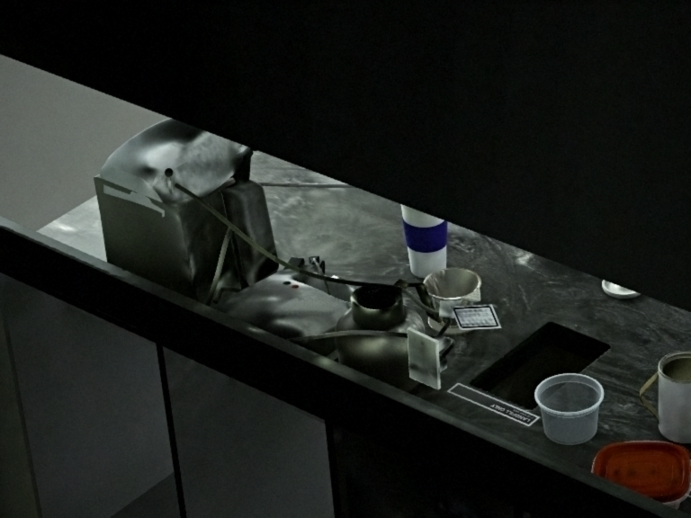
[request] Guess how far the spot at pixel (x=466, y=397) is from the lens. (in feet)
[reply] 14.7ft
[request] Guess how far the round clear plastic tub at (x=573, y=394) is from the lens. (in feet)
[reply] 14.4ft
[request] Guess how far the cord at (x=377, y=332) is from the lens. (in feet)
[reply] 14.4ft
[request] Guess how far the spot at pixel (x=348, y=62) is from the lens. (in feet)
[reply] 13.1ft
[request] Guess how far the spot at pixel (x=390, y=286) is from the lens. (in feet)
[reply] 14.6ft
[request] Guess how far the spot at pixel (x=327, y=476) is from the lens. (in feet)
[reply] 17.2ft
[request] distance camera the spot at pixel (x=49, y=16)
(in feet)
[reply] 14.7ft
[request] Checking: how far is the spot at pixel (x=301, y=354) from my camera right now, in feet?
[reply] 14.6ft
